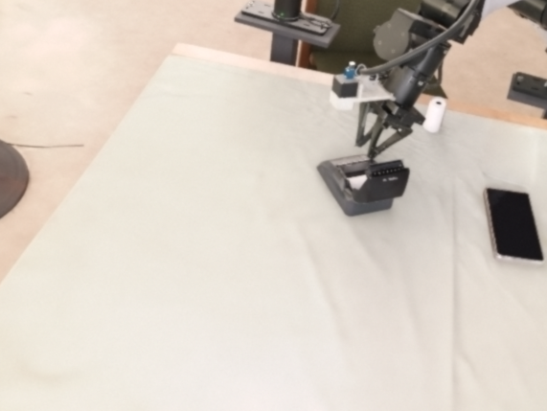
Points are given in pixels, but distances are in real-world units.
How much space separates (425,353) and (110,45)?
5.868 ft

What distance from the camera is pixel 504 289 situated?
1099mm

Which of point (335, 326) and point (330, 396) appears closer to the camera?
point (330, 396)

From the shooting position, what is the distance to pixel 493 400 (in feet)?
3.137

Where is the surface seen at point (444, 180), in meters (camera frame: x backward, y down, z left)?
(-1.275, -0.044, -0.302)

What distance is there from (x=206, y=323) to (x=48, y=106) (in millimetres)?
1367

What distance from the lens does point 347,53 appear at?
1.995 m

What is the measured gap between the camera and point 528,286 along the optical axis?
110.8 cm

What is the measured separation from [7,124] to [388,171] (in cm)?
136.1

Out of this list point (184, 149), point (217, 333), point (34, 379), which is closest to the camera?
point (34, 379)

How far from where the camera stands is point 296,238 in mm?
1139

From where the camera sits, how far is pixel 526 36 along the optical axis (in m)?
2.788

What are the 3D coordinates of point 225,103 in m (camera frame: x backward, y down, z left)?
(-1.380, -0.193, 0.089)

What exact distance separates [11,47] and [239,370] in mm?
1788

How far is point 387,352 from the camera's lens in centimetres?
99.8

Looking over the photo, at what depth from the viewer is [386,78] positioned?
3.545ft

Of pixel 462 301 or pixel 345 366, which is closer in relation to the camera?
pixel 345 366
